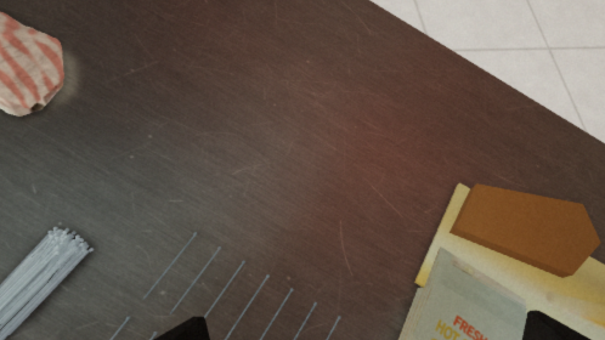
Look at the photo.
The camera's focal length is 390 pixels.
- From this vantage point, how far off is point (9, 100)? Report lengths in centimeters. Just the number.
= 69.8
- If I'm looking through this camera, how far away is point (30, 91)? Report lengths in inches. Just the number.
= 27.6
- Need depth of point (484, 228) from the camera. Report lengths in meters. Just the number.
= 0.609
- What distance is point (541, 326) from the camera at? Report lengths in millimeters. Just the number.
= 86
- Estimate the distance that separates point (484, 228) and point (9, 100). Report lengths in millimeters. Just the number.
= 760
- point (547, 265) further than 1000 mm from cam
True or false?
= False.
